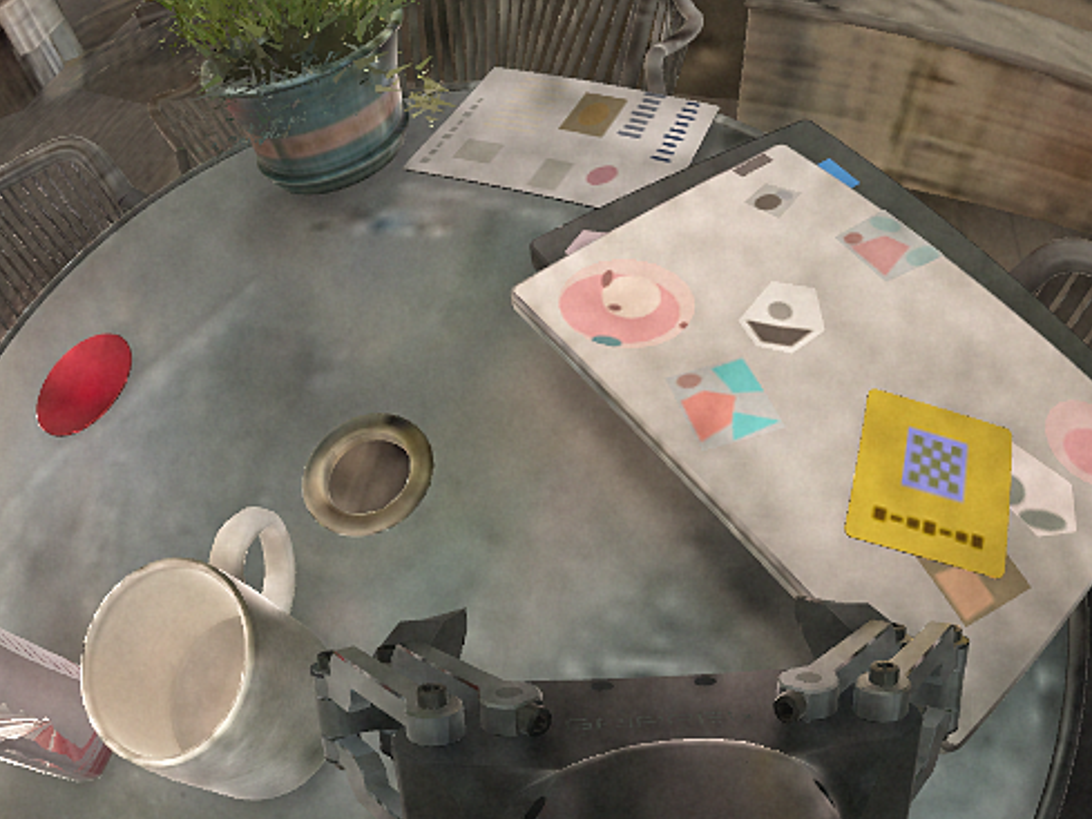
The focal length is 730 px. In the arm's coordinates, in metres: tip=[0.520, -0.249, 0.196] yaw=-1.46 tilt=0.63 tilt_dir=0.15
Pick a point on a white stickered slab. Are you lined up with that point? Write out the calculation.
White stickered slab: pixel (782, 264)
Going straight down, the gripper lands at: (628, 675)
Error right in the image: about 0.096 m
Error up in the image: about 0.204 m
Image right, in the arm's axes = (cos(yaw), sin(yaw)) = (cos(-1.46), sin(-1.46)) = (0.111, -0.994)
Image up, in the arm's axes = (-sin(yaw), cos(yaw)) = (0.994, 0.111)
Move = error right * image right + error up * image up = 0.096 * (0.111, -0.994) + 0.204 * (0.994, 0.111) = (0.213, -0.073) m
Goal = tip + move = (0.520, -0.249) + (0.213, -0.073) = (0.733, -0.322) m
Distance to move = sqrt(0.213^2 + (-0.073)^2) = 0.225 m
Lined up (within 0.02 m)? 0.225 >= 0.02, so no
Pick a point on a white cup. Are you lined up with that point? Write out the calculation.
White cup: pixel (228, 657)
Going straight down, the gripper lands at: (628, 675)
Error right in the image: about -0.199 m
Error up in the image: about 0.007 m
Image right, in the arm's axes = (cos(yaw), sin(yaw)) = (cos(-1.46), sin(-1.46)) = (0.111, -0.994)
Image up, in the arm's axes = (-sin(yaw), cos(yaw)) = (0.994, 0.111)
Move = error right * image right + error up * image up = -0.199 * (0.111, -0.994) + 0.007 * (0.994, 0.111) = (-0.015, 0.199) m
Goal = tip + move = (0.520, -0.249) + (-0.015, 0.199) = (0.505, -0.050) m
Distance to move = sqrt((-0.015)^2 + 0.199^2) = 0.200 m
Lined up (within 0.02 m)? 0.200 >= 0.02, so no
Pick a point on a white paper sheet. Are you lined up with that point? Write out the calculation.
White paper sheet: pixel (505, 146)
Going straight down, the gripper lands at: (628, 675)
Error right in the image: about -0.072 m
Error up in the image: about 0.395 m
Image right, in the arm's axes = (cos(yaw), sin(yaw)) = (cos(-1.46), sin(-1.46)) = (0.111, -0.994)
Image up, in the arm's axes = (-sin(yaw), cos(yaw)) = (0.994, 0.111)
Move = error right * image right + error up * image up = -0.072 * (0.111, -0.994) + 0.395 * (0.994, 0.111) = (0.385, 0.115) m
Goal = tip + move = (0.520, -0.249) + (0.385, 0.115) = (0.905, -0.134) m
Distance to move = sqrt(0.385^2 + 0.115^2) = 0.402 m
Lined up (within 0.02 m)? 0.402 >= 0.02, so no
